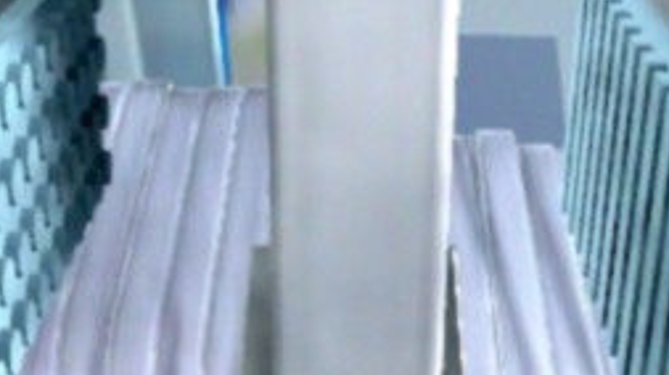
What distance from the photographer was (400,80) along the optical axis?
8.5 centimetres

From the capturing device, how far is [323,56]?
8.5 cm

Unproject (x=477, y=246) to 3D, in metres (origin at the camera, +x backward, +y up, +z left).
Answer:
(-0.381, -0.018, -0.042)

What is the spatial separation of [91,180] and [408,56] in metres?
0.036

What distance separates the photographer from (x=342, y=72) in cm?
8.5

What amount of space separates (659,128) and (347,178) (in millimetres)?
21

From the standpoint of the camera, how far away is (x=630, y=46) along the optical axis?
0.089 metres

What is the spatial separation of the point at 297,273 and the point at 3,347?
21mm

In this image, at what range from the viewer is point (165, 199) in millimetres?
397

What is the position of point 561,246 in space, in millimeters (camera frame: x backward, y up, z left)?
(-381, -18, -67)

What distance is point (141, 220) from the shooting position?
38.8 cm

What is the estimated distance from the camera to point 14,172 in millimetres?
83

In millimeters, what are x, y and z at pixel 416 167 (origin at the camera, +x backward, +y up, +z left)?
(-88, 1, -6)

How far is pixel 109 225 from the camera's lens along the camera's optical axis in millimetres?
383

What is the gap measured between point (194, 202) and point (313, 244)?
0.307 metres

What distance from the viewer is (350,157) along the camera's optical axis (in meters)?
0.088
